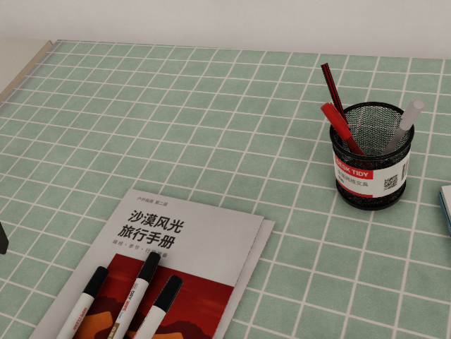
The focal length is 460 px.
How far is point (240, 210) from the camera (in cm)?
59.3
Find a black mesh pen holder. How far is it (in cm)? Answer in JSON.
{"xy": [363, 188], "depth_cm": 51.9}
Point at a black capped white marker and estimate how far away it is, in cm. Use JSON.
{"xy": [77, 313], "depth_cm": 52.6}
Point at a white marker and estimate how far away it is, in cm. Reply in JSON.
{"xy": [151, 323], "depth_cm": 45.0}
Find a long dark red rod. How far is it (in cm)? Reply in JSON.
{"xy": [331, 86], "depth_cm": 51.2}
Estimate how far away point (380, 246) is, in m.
0.517
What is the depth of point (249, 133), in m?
0.679
